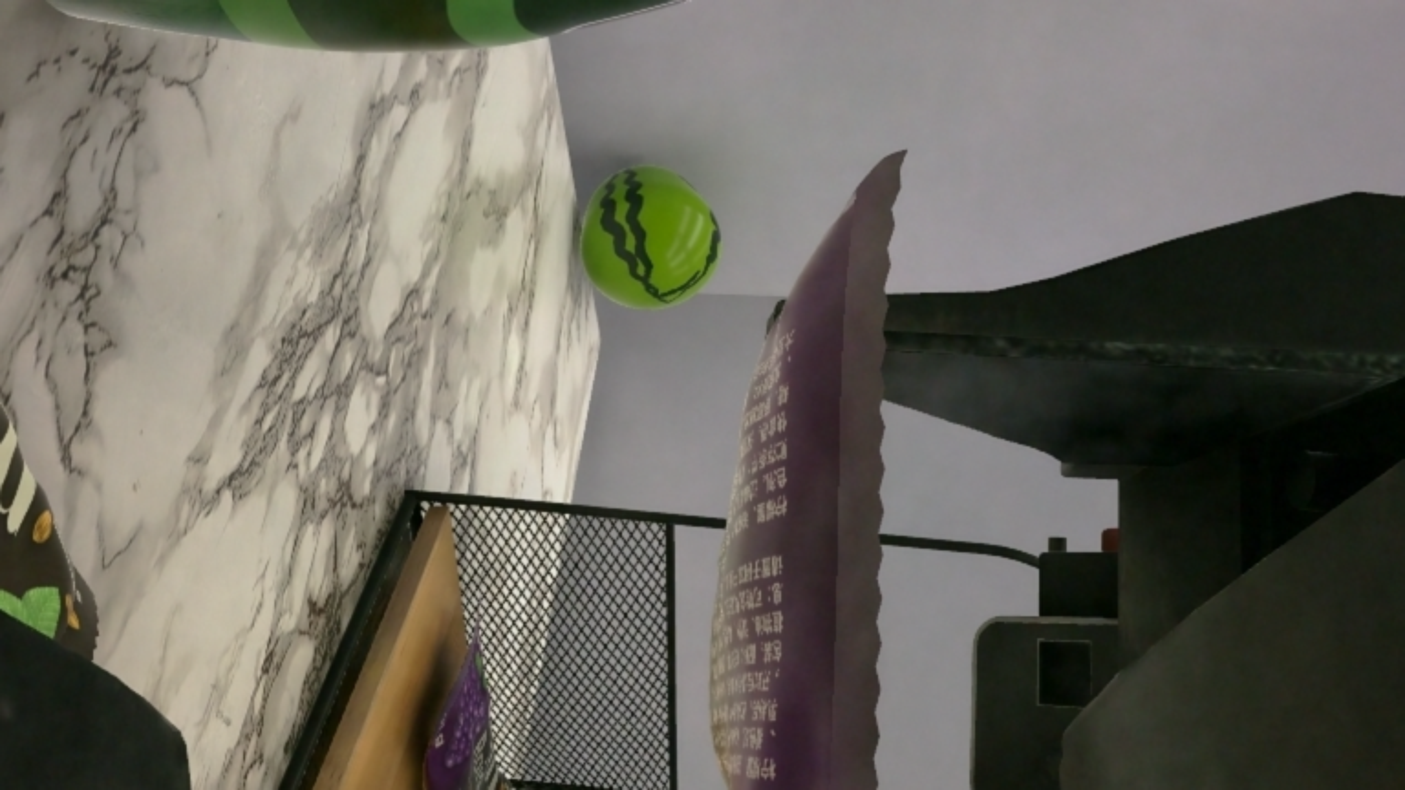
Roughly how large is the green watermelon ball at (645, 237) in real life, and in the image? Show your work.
Actual span: about 8.2 cm
Opposite edges: (596, 188), (698, 290)
Span in the image = sqrt((698 - 596)^2 + (290 - 188)^2) = 144 px
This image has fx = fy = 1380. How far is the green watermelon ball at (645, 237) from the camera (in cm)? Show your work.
Depth = focal length * actual span / span in the image = 1380 * 8.2 / 144 = 78.6 cm
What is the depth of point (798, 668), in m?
0.120
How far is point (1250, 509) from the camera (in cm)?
21.4
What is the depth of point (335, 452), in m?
0.429
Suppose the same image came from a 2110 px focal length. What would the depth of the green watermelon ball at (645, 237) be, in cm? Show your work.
Depth = focal length * actual span / span in the image = 2110 * 8.2 / 144 = 120.2 cm
